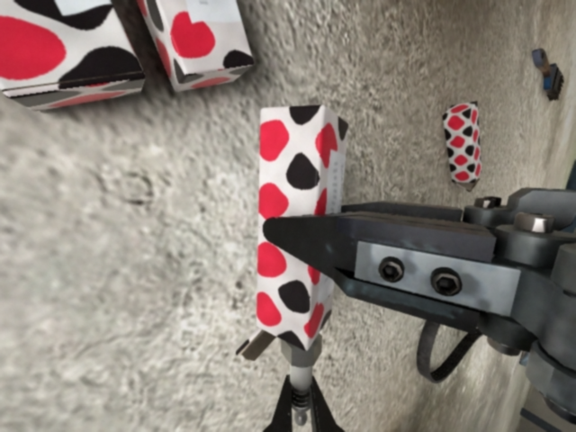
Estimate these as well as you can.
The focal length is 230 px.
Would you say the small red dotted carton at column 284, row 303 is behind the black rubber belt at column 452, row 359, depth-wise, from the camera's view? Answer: no
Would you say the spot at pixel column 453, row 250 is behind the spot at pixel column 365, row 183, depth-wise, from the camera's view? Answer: no
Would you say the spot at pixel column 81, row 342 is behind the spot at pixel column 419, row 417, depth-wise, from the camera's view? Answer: no
